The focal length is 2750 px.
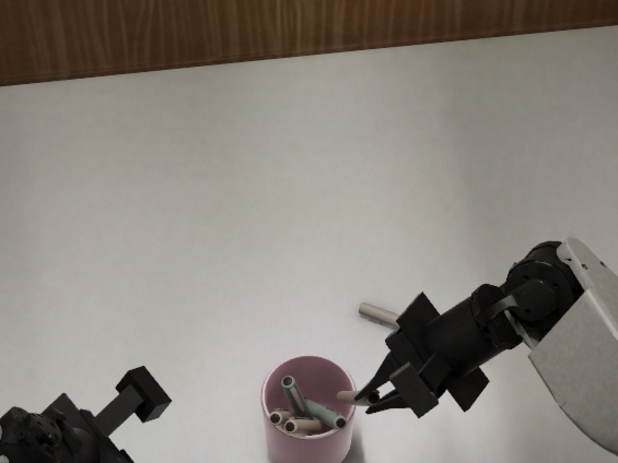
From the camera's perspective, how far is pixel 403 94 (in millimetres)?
2926

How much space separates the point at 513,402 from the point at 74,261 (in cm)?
47.2

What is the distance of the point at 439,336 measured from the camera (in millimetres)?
2427

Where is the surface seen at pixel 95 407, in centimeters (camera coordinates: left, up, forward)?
(21.2, -17.6, 273.8)

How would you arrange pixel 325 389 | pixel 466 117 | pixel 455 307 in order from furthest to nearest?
pixel 466 117, pixel 325 389, pixel 455 307

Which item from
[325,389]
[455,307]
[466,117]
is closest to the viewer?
[455,307]

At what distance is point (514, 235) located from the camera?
9.320 ft

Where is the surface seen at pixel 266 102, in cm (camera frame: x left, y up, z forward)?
(4.5, 13.7, 292.0)

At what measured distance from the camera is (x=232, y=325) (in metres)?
2.786

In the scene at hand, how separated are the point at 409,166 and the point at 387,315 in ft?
0.611

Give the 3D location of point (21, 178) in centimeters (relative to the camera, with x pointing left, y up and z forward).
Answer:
(30.0, 5.5, 287.1)

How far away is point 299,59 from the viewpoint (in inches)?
116.06

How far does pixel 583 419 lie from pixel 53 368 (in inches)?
25.62

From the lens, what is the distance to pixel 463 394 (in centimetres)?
243.7

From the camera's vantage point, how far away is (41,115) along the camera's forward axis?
9.548 ft

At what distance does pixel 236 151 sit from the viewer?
2890mm

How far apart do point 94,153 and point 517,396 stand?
518mm

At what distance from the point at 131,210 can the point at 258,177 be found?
0.450ft

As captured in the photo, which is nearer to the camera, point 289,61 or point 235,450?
point 235,450

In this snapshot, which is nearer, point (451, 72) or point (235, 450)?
point (235, 450)

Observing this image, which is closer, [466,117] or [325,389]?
[325,389]

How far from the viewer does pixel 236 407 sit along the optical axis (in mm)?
2739

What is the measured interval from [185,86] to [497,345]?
659 millimetres
